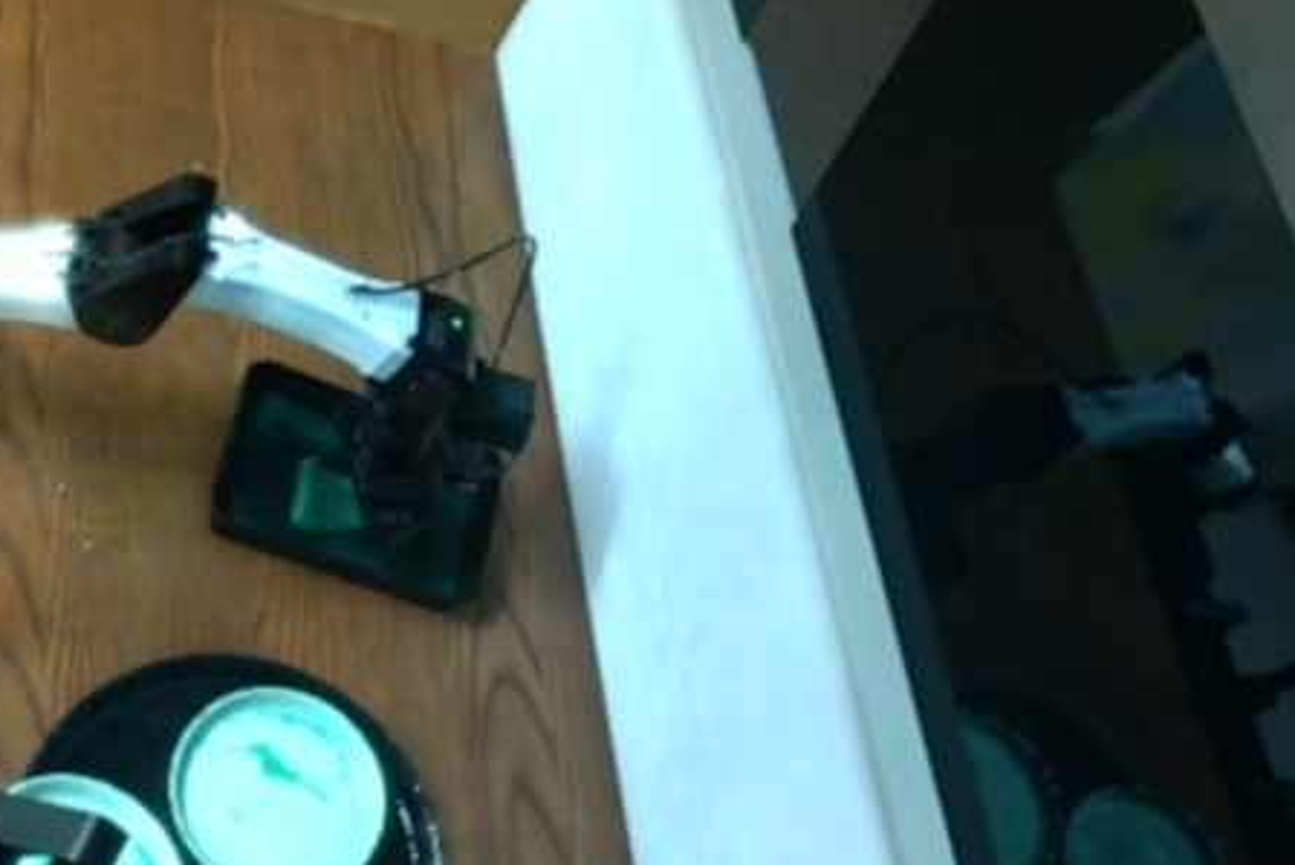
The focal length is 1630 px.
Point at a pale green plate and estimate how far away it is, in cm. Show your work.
Position in the image: (270, 765)
Edges: (170, 794), (383, 794)
Span in pixels = 383 - 170 = 213 px
Physical span ~ 18.2 cm
Distance from the camera = focal length * physical span / span in pixels = 1630 * 18.2 / 213 = 139.3 cm
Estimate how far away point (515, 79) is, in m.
1.897
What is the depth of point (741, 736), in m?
1.378
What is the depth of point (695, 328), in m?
1.496
